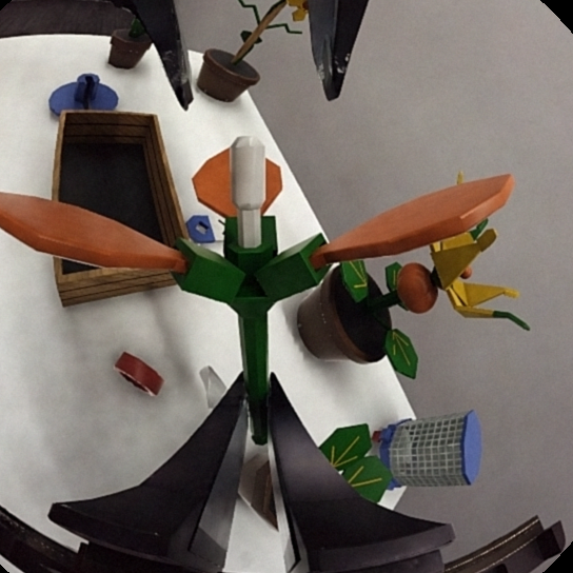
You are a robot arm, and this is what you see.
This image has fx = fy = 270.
<question>What's the distance to the point at x=182, y=337 from the camera position in m?</question>
<answer>0.162 m.</answer>
<question>Could you estimate how far the cage seen at x=439, y=452 is from the camera in m?</question>
<answer>0.173 m.</answer>
<question>Find the real distance, not the image one, between the pumpkin plant seen at x=324, y=329 and the cage seen at x=439, y=452. Give it in m.</question>
<answer>0.152 m.</answer>
<question>Of the point at x=142, y=431 and the pumpkin plant seen at x=324, y=329, which lies nearer to the camera?</question>
<answer>The point at x=142, y=431.</answer>
<question>How much more remote from the camera is the point at x=107, y=473 than the petal seen at x=72, y=228 in m?</question>
<answer>0.063 m.</answer>
<question>Find which of the point at x=245, y=554 and the flower stem seen at x=245, y=256 lies farther from the camera.</question>
<answer>The point at x=245, y=554.</answer>
<question>What's the range from the camera to the climbing potted plant seen at x=226, y=76 in m?</question>
<answer>0.252 m.</answer>
